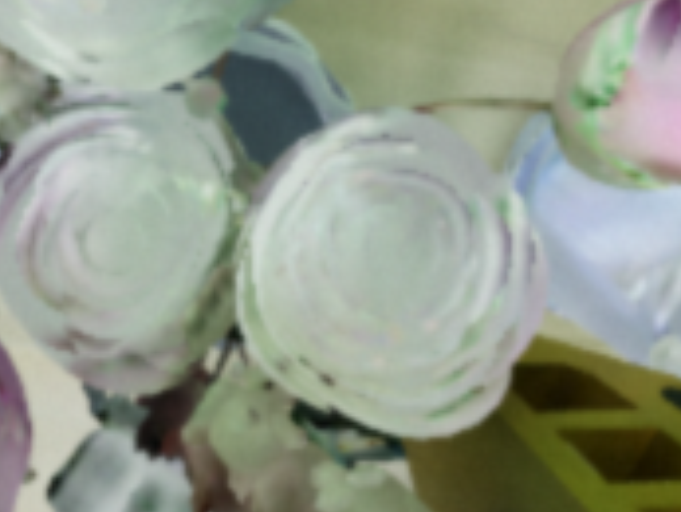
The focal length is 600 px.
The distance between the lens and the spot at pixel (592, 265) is 240 millimetres.
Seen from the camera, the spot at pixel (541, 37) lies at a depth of 265 millimetres.
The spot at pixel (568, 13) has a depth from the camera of 263 millimetres.
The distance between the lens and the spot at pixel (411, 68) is 259 millimetres.
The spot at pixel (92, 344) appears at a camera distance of 81 millimetres.
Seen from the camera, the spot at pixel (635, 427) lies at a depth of 73 millimetres.
